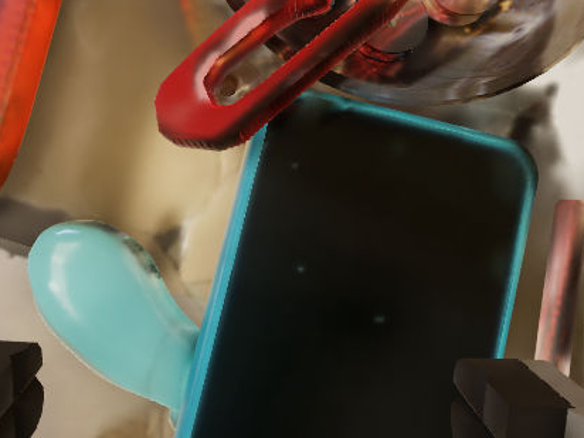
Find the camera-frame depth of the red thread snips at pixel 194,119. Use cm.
approximately 9.9 centimeters
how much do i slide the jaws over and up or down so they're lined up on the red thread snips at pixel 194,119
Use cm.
left 1.1 centimeters / up 5.0 centimeters
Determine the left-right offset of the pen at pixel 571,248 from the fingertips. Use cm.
right 9.2 centimeters
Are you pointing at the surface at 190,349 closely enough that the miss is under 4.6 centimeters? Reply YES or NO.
YES
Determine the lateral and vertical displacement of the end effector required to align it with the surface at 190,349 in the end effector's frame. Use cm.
left 1.6 centimeters / down 1.5 centimeters
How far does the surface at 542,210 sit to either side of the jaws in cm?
right 8.9 centimeters
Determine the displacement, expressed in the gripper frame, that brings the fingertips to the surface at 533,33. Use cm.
right 7.7 centimeters / up 7.4 centimeters / forward 4.7 centimeters
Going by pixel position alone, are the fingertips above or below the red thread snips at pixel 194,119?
below
